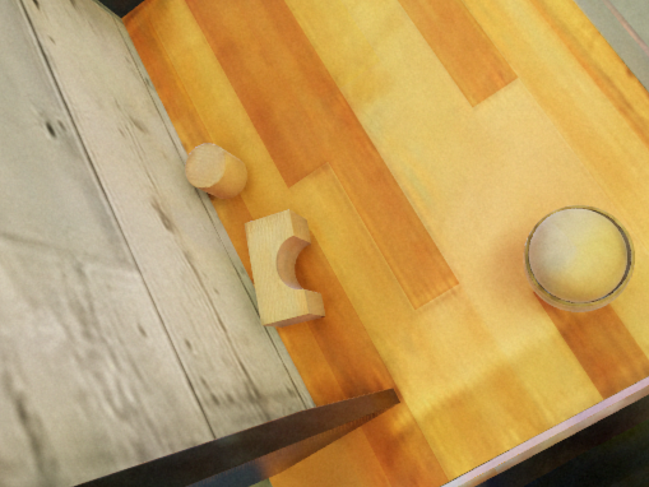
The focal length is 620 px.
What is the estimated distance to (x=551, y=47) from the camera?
1.138 feet

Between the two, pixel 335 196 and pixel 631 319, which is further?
pixel 335 196

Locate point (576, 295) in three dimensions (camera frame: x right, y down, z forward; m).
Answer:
(0.107, 0.022, 0.258)

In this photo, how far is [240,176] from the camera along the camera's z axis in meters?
0.389

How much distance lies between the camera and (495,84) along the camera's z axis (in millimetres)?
354

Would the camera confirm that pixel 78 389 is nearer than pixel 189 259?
Yes

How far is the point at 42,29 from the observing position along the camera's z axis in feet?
1.073

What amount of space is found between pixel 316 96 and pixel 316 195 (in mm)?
65

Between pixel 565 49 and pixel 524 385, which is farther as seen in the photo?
pixel 565 49

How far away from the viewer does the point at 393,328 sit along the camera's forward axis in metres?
0.351

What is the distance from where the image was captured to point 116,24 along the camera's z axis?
1.442 ft

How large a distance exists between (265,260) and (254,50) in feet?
0.501

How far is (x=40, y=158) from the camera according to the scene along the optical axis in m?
0.254

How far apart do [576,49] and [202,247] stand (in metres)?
0.238

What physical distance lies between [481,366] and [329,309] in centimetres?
9.3

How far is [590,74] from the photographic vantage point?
13.28 inches

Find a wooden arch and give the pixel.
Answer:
(277, 296)

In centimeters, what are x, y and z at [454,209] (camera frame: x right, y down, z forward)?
(7.4, -1.9, 35.0)
